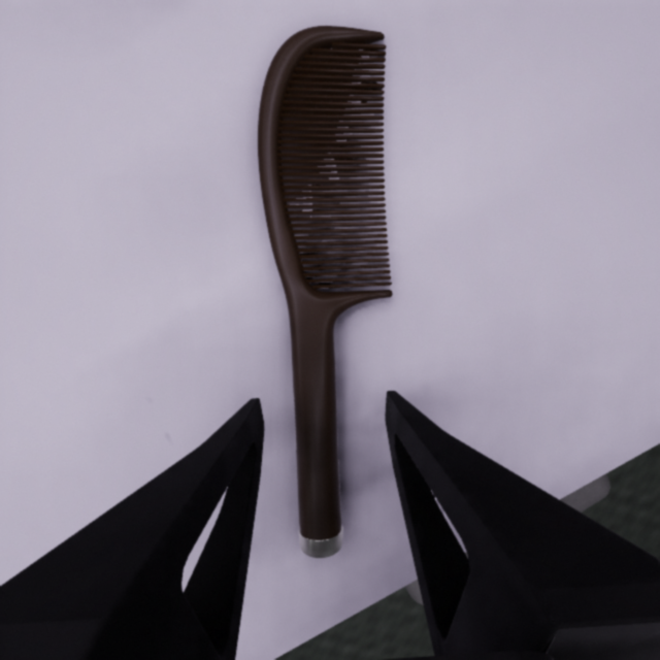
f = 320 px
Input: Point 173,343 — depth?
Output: ~0.137 meters
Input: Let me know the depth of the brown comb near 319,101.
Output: ~0.125 meters
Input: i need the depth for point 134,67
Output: ~0.127 meters
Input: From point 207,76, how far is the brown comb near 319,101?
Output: ~0.047 meters
